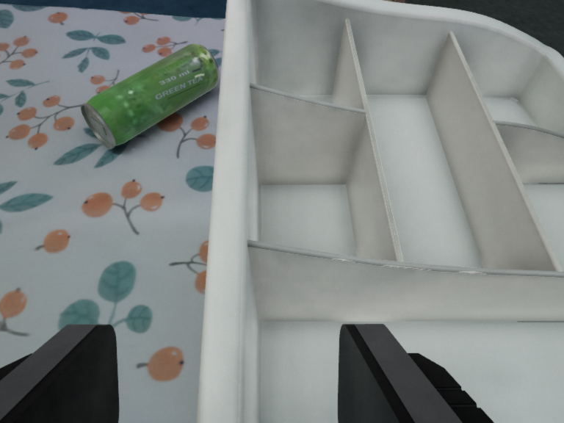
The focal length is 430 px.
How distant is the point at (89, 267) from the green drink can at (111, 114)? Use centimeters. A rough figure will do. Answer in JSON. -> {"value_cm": 15}
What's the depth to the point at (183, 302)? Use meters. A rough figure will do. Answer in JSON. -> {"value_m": 0.36}
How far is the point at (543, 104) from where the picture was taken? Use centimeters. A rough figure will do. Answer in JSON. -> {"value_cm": 20}
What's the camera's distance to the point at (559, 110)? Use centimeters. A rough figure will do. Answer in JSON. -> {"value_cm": 20}
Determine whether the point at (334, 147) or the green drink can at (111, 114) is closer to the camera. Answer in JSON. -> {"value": "point at (334, 147)"}
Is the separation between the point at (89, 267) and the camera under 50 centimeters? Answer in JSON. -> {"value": true}
